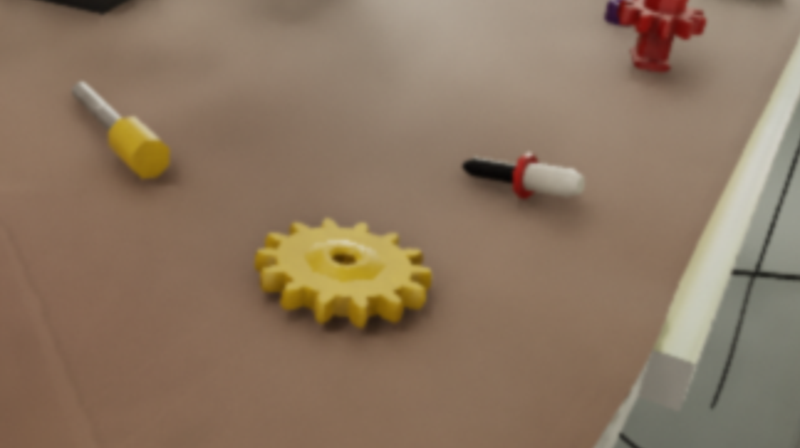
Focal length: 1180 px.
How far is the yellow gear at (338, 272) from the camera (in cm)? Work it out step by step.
Actual span ≈ 7.7 cm
Edges: (255, 261), (430, 285)
Span in pixels = √((430 - 255)² + (285 - 261)²) = 177 px
Distance = focal length × actual span / span in pixels = 1180 × 7.7 / 177 = 51.3 cm
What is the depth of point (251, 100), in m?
0.689
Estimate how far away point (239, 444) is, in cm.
41.8
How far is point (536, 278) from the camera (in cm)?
53.8
